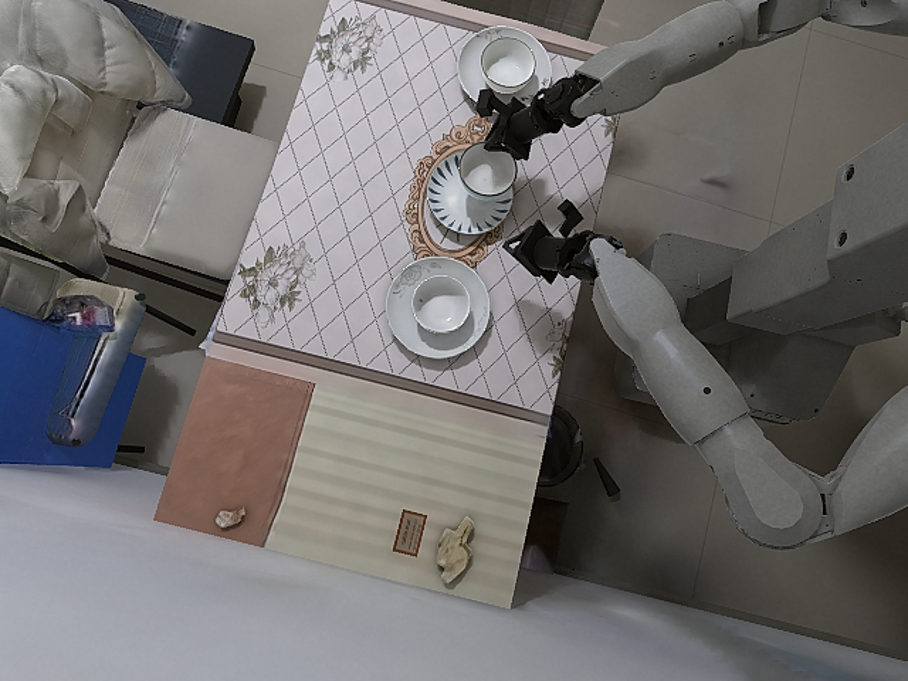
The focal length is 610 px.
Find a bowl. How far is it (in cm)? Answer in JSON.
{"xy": [475, 180], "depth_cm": 126.0}
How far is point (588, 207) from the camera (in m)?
1.326
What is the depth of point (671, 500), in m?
1.970
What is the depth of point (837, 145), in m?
2.230
